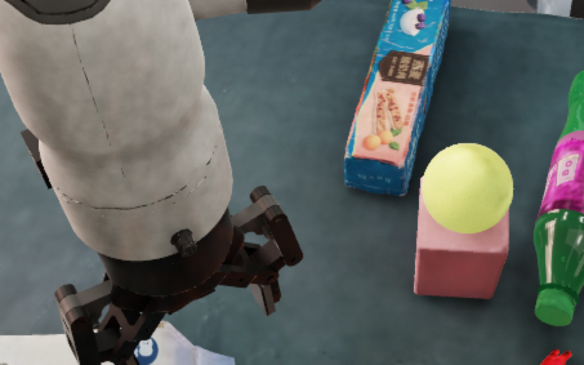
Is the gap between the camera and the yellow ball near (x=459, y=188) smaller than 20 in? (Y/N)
N.
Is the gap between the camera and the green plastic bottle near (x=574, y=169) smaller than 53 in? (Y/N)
Y.
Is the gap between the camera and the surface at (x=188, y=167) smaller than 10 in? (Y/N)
N.
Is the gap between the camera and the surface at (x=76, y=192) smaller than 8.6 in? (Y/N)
N.
